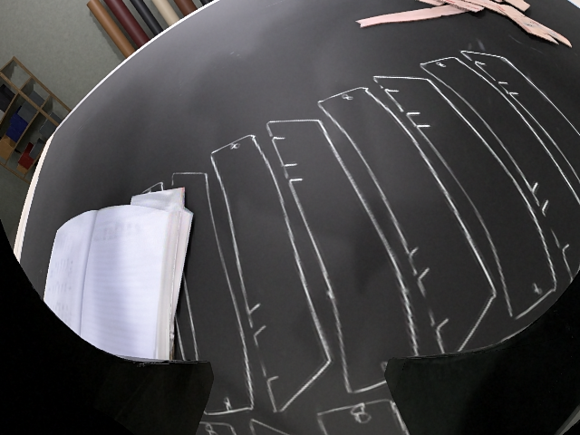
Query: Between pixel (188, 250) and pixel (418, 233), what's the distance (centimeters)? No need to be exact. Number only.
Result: 18
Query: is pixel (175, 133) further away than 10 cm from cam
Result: yes
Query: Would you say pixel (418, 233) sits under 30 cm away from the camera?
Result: yes
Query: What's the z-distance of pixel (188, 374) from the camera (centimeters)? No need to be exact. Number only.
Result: 8
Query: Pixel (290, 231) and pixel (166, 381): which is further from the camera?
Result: pixel (290, 231)
